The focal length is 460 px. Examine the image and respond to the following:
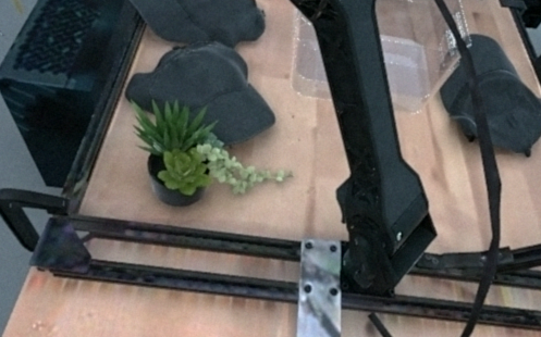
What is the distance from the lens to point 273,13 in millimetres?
865

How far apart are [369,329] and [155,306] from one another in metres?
0.247

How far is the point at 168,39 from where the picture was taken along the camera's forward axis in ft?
2.524

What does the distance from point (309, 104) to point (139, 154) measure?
0.902ft

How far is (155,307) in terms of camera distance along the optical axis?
0.519 metres

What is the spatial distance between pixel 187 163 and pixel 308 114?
25.7 cm

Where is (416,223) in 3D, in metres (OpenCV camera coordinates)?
(0.143, 0.054, 0.451)

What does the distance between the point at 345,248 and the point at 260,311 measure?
0.128m

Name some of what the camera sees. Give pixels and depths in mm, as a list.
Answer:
- small green plant (170, 165): 534 mm

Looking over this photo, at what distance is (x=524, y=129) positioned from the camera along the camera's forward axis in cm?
73.4

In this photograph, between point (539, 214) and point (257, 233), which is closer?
point (257, 233)

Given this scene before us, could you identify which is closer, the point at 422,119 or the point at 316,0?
the point at 316,0

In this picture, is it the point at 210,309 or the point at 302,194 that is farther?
the point at 302,194

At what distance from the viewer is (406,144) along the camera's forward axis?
2.341 feet

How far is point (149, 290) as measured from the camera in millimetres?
529

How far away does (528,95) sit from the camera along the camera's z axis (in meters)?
0.759

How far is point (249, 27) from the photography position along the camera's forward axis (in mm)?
796

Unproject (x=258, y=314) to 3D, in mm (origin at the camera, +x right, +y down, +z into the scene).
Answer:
(-14, 168, 529)
